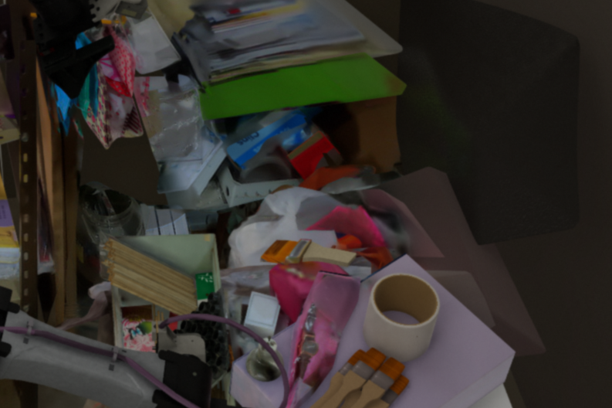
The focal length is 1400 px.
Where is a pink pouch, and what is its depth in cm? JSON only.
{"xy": [327, 311], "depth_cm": 177.5}
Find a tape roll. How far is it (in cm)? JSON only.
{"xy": [404, 347], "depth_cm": 172.0}
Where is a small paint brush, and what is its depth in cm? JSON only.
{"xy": [372, 388], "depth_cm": 169.3}
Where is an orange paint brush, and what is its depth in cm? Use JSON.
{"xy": [292, 251], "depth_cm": 189.6}
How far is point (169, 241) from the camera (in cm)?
198.0
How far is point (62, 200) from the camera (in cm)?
281.2
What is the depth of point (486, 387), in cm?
177.8
